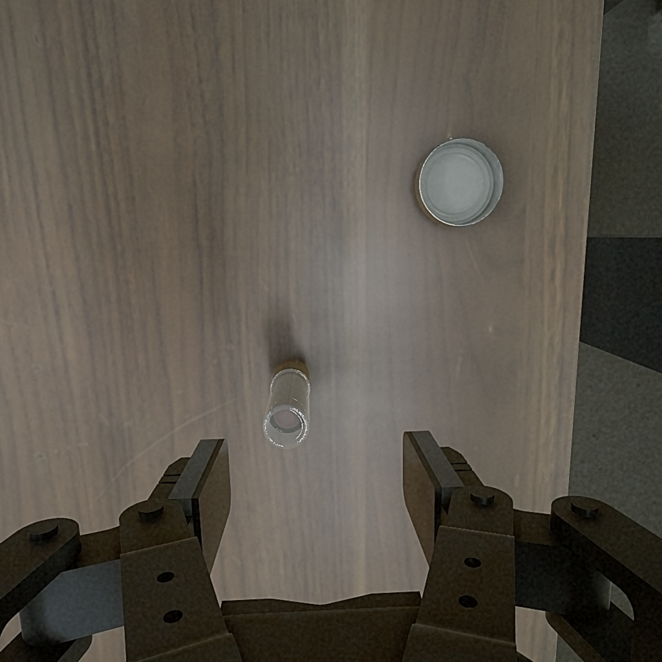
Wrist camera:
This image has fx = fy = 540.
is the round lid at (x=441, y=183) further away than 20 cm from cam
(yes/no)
Yes.
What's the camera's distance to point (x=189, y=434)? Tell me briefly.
In camera coordinates, point (x=189, y=434) has a depth of 27.2 cm.
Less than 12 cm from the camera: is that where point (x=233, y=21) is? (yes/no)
No.
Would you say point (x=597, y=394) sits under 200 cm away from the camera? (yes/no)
Yes.
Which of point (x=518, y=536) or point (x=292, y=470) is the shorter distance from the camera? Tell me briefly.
In the depth comparison of point (x=518, y=536) and point (x=292, y=470), the closer one is point (x=518, y=536).
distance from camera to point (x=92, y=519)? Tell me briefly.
Looking through the camera, point (x=92, y=519) is about 27.8 cm away.
